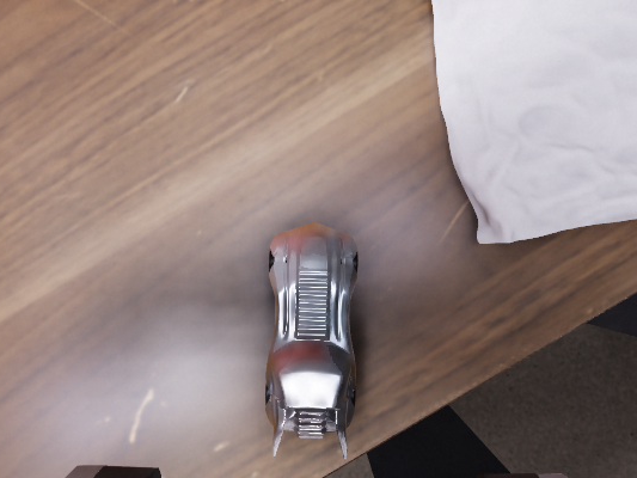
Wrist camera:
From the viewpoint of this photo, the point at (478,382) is 163 mm away.
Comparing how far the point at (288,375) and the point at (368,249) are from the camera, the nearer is the point at (288,375).
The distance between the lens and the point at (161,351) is 158 mm.
